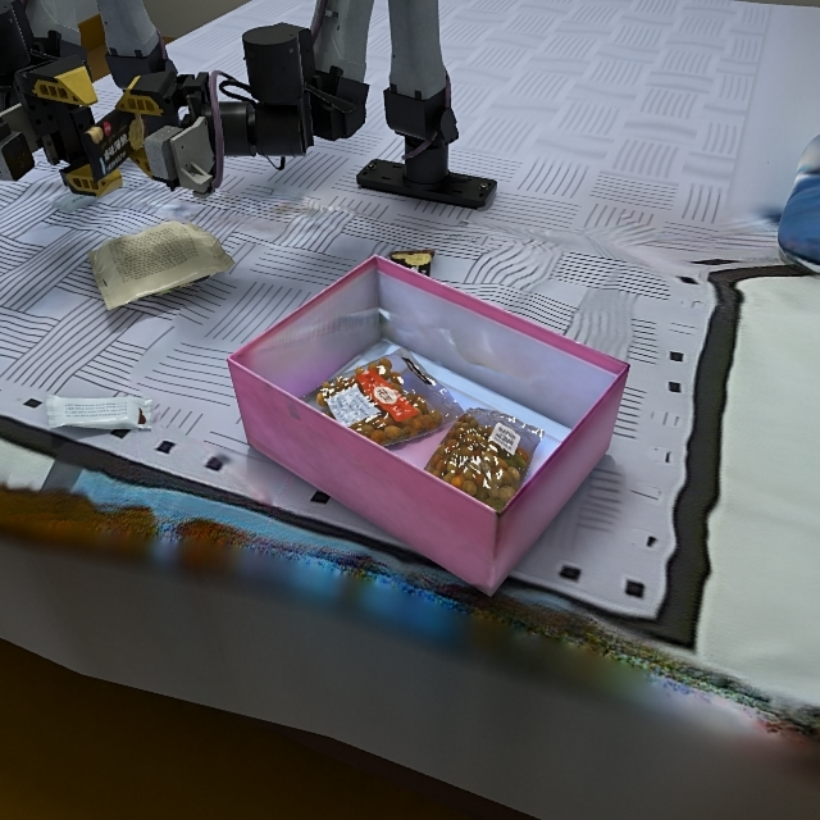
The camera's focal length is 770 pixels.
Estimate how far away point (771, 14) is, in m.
1.753
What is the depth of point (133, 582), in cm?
72.3
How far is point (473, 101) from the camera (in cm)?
138.2
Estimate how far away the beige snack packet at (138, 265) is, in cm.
92.5
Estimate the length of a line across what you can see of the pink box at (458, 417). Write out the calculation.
Physical size ~ 30.6 cm
Edges: (292, 312), (575, 490)
Apparent size = sqrt((575 - 292)**2 + (490 - 312)**2) = 334 px
